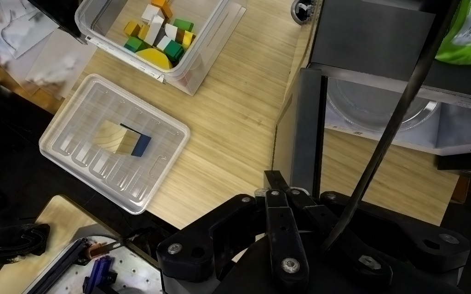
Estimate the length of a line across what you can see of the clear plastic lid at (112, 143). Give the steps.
Physical size ≈ 23.3 cm
Opposite edges: (87, 185), (140, 99)
Size in pixels = √((140 − 87)² + (185 − 99)²) = 101 px
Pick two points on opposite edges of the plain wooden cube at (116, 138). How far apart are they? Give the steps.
Physical size ≈ 5.2 cm
Opposite edges: (110, 151), (122, 126)
Size in pixels = √((122 − 110)² + (151 − 126)²) = 28 px
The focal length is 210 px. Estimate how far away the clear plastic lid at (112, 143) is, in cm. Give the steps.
Depth = focal length × physical size ÷ size in pixels = 210 × 23.3 ÷ 101 = 48.4 cm
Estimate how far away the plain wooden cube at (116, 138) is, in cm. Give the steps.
Depth = focal length × physical size ÷ size in pixels = 210 × 5.2 ÷ 28 = 39.0 cm
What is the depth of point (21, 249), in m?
0.491
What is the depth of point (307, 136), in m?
0.224
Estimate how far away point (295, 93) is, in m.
0.245
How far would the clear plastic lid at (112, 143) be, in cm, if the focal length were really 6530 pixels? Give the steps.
Depth = focal length × physical size ÷ size in pixels = 6530 × 23.3 ÷ 101 = 1506.4 cm
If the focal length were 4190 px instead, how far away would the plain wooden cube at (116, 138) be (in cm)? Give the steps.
Depth = focal length × physical size ÷ size in pixels = 4190 × 5.2 ÷ 28 = 778.1 cm
